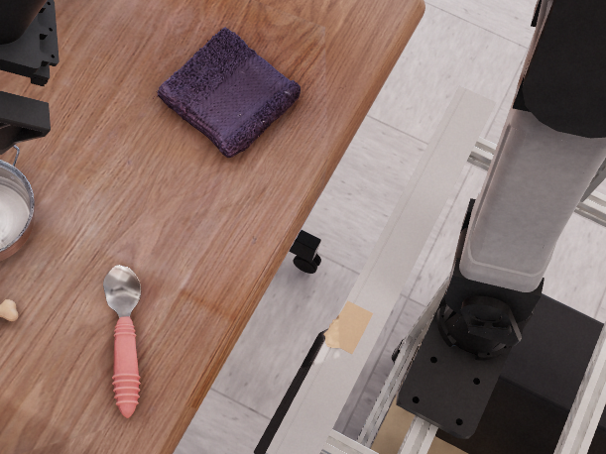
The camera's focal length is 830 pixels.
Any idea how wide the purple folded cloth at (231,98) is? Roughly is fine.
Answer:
10 centimetres
